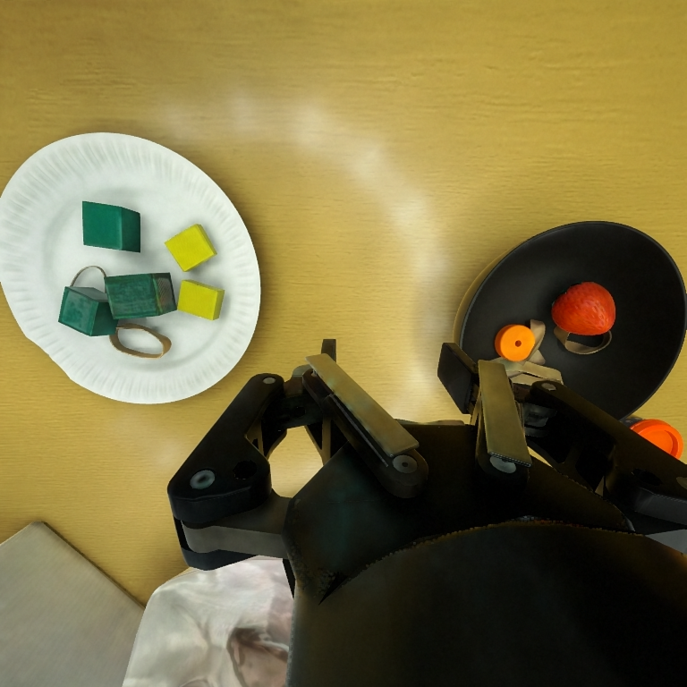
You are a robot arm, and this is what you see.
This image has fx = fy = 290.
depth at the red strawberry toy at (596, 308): 236mm
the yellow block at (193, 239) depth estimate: 250mm
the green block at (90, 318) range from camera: 244mm
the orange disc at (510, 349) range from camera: 275mm
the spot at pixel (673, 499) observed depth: 72mm
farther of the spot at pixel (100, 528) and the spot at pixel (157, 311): the spot at pixel (100, 528)
